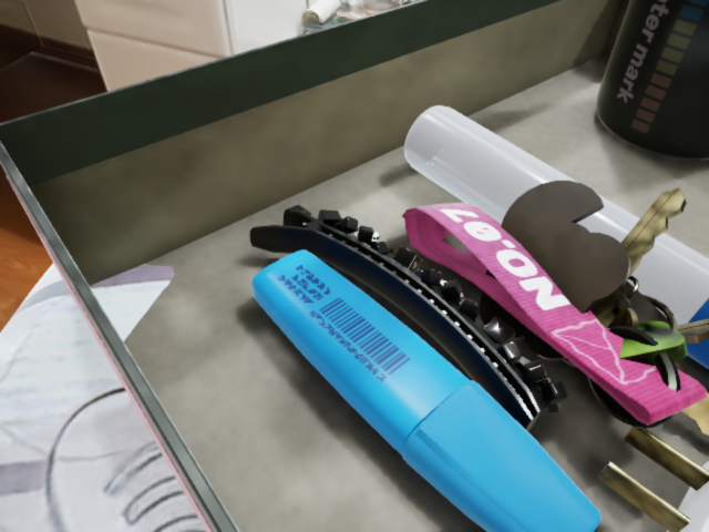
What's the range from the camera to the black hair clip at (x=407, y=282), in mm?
roughly 150mm
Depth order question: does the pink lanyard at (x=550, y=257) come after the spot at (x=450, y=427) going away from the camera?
yes
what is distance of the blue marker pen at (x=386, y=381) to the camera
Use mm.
roughly 124mm
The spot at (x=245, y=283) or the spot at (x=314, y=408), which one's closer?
the spot at (x=314, y=408)
